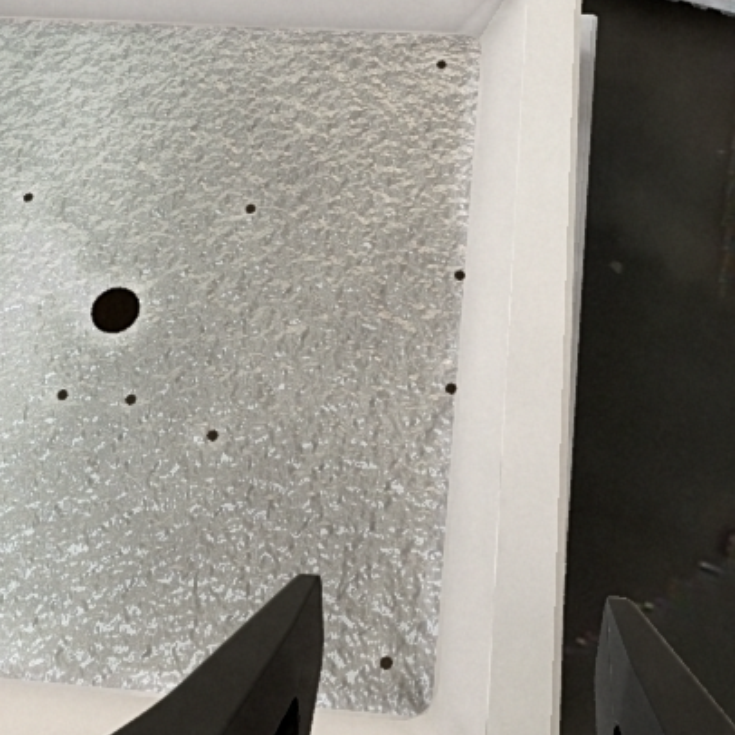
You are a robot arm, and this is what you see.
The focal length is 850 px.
The distance of the surface at column 621, row 609 from the surface at column 15, row 229 is about 16.6 cm.
The surface at column 257, row 31 appears at a camera distance of 21.6 cm.
A straight line from the surface at column 178, row 511 to the surface at column 216, row 107 would be 9.8 cm long.
